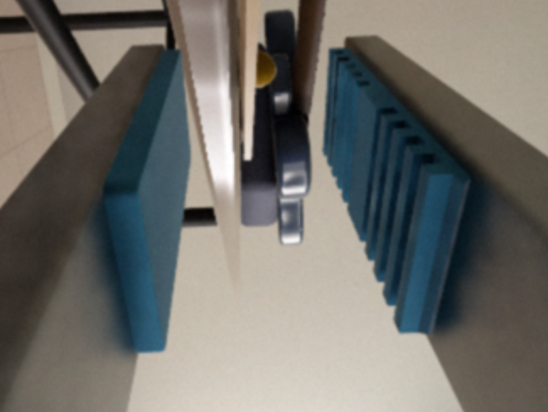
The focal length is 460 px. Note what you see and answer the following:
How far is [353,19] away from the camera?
5.831 ft

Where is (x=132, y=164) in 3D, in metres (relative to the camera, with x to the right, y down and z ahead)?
(-0.013, -0.004, 0.041)

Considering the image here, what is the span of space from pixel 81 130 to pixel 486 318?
0.042m

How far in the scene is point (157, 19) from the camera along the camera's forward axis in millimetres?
953

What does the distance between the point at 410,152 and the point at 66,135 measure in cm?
3.4

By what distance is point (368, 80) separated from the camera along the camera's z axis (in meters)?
0.063

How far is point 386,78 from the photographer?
60mm

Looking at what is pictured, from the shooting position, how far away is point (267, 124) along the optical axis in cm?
61.5

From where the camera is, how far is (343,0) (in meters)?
1.743

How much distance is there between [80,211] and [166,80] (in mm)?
33

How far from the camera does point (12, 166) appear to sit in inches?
58.46

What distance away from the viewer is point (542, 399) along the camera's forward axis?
3.4 cm

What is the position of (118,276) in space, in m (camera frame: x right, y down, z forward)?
(-0.015, 0.006, 0.043)

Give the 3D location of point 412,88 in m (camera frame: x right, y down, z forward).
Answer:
(0.017, -0.015, 0.056)

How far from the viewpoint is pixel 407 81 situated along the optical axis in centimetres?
5.8

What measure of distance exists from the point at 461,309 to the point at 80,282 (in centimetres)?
3.4
